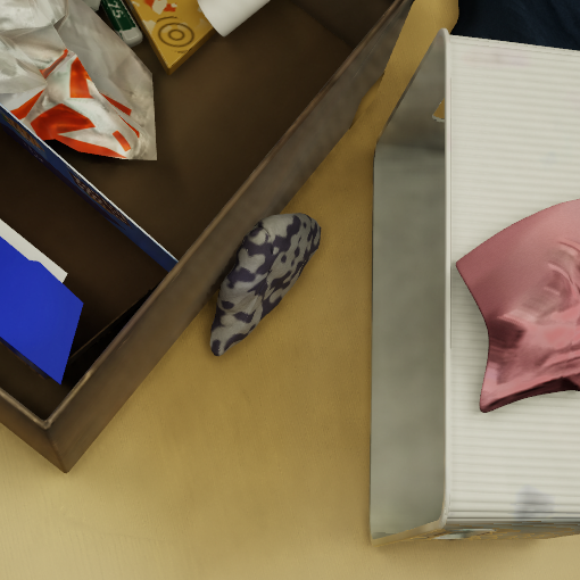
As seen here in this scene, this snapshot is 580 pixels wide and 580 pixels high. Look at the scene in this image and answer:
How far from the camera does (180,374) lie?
126.6 centimetres

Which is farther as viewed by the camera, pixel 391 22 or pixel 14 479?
pixel 14 479

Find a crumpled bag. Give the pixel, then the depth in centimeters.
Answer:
[77, 63], 115.2 centimeters

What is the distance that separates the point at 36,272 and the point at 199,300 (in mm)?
233

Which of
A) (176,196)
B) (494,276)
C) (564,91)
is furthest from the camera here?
(176,196)

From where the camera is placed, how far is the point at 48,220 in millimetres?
1196

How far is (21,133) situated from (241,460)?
0.359 meters

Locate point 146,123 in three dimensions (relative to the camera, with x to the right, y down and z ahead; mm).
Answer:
(-123, -142, 1185)

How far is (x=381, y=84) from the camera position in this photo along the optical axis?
135.3 centimetres

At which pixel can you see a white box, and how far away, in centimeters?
[573,142], 105.7 centimeters

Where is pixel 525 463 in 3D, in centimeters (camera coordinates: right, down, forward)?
(16.9, 12.4, 99.3)

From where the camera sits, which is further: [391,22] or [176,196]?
[176,196]

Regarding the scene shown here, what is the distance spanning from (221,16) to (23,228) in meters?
0.250

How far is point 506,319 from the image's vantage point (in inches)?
37.77

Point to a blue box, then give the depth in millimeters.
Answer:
(89, 268), 1190 millimeters

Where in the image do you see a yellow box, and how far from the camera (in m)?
[176, 7], 1.237 m

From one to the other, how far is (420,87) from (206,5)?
198mm

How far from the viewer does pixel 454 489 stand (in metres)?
0.980

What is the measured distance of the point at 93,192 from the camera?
3.513 ft

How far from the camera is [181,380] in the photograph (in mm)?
1265

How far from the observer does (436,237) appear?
1.317 metres
